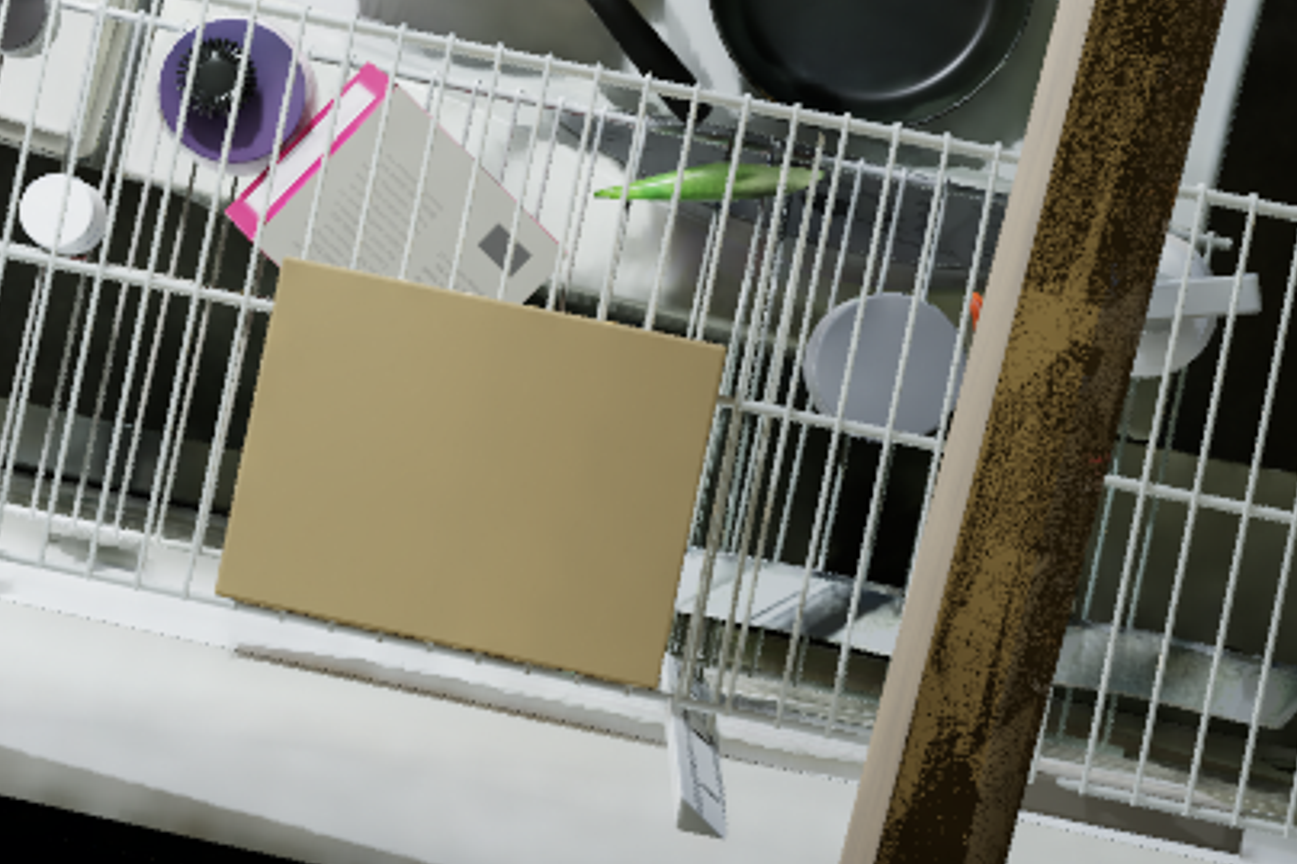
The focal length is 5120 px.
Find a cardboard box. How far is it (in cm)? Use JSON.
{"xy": [406, 412], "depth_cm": 249.4}
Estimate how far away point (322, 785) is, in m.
1.91
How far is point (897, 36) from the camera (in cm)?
326.6
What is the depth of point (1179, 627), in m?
3.97
